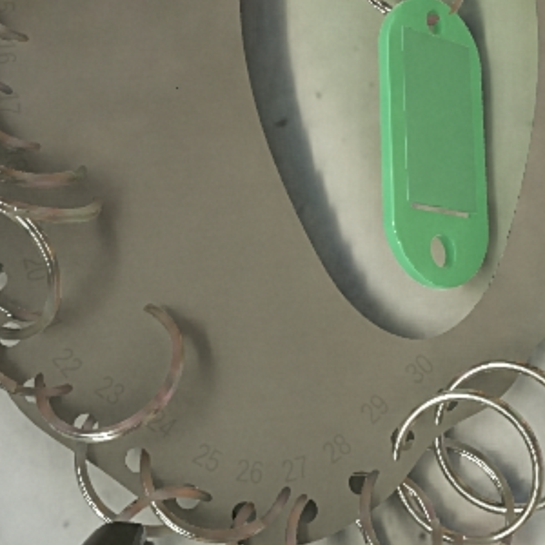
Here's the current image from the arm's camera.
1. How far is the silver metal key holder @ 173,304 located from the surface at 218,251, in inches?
Somewhere around 0.4 inches.
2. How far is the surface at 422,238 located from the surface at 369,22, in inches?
Somewhere around 1.8 inches.
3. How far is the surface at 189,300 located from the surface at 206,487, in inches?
Somewhere around 1.2 inches.
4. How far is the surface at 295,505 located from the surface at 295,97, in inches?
Somewhere around 2.7 inches.
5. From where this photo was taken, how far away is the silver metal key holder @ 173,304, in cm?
That's 20.8 centimeters.
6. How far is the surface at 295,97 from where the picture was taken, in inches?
The depth is 8.8 inches.
